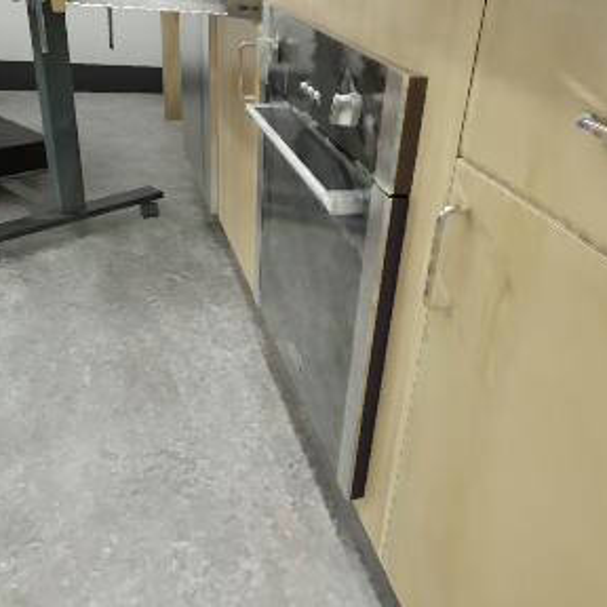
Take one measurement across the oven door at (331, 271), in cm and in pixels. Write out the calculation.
True size ≈ 50.3 cm
Edge pixels: (325, 135), (341, 493)
Size in the image = √((341 − 325)² + (493 − 135)²) = 358 px
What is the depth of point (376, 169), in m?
0.709
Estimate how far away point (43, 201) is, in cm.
189.6
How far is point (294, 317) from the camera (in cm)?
109.3
